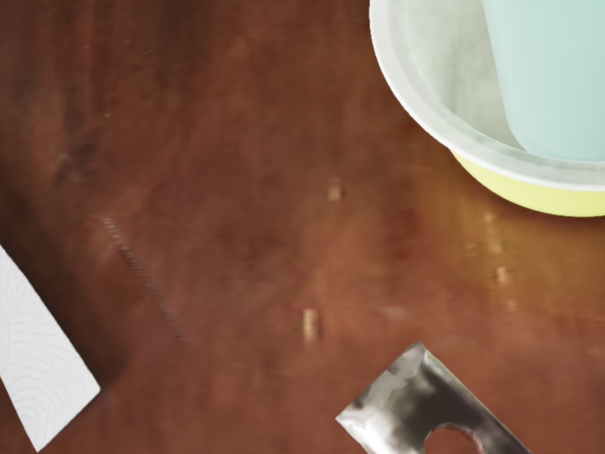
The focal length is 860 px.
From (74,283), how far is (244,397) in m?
0.082

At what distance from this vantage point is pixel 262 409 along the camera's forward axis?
0.284 m

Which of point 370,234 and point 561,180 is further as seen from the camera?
point 370,234

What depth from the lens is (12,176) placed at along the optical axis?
348 millimetres

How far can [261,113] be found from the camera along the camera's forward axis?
0.337 meters

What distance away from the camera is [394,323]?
0.287 metres

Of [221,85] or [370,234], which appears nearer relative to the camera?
[370,234]

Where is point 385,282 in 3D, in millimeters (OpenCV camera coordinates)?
(29, 19, 295)

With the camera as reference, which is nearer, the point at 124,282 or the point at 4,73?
the point at 124,282

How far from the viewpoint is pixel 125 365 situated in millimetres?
301

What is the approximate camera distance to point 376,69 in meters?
0.335

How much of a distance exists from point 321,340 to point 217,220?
0.207 feet

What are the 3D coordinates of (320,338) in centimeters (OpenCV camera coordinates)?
(0.6, 3.8, 29.0)

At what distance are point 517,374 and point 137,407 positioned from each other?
0.128m

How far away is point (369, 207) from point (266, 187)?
0.133 ft

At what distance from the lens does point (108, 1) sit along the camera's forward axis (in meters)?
0.381

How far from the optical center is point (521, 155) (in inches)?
9.39
